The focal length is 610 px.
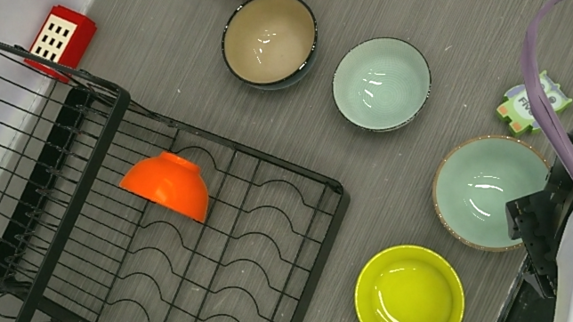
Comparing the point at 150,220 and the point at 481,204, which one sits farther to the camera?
the point at 150,220

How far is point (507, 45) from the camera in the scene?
2.371ft

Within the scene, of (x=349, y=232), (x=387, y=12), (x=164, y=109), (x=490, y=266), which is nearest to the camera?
(x=490, y=266)

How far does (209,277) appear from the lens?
765 millimetres

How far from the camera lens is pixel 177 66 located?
0.851 meters

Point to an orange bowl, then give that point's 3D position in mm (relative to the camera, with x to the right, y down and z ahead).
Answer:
(160,186), at (-143, 29, 687)

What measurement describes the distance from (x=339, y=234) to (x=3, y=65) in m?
0.543

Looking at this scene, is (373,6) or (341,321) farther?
(373,6)

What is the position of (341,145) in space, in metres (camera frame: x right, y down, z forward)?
(0.068, -0.019, 0.754)

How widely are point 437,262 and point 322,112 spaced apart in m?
0.238

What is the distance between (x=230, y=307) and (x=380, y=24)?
0.403 metres

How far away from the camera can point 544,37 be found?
2.338 feet

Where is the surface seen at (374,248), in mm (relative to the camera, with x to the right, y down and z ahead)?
(103, 103, 714)

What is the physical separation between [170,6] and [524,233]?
59.9 cm

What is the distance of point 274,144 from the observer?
0.781 m

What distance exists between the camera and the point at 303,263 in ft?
2.408

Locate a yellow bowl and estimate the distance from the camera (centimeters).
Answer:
[422,287], 67.7 centimeters

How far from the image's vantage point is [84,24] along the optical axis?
88.0cm

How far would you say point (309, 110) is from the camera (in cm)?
77.7

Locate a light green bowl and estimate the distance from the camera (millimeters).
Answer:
(395, 79), 738 millimeters
